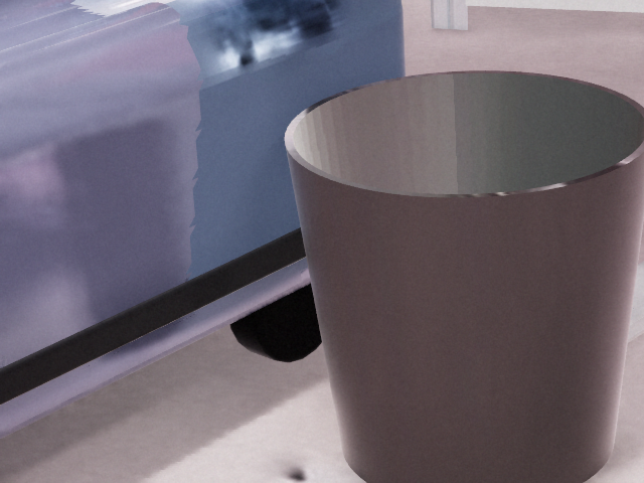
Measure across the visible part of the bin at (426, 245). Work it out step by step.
True size ≈ 26.5 cm
Edge pixels: (310, 276), (635, 276)
Size in pixels = 635 - 310 = 325 px
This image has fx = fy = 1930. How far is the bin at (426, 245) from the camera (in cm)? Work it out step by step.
Distance = focal length × true size / size in pixels = 1930 × 26.5 / 325 = 157.4 cm
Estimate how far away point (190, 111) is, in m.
1.57
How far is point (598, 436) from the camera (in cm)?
161.5
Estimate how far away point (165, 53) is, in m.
1.55
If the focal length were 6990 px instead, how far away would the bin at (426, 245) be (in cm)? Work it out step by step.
Distance = focal length × true size / size in pixels = 6990 × 26.5 / 325 = 570.0 cm
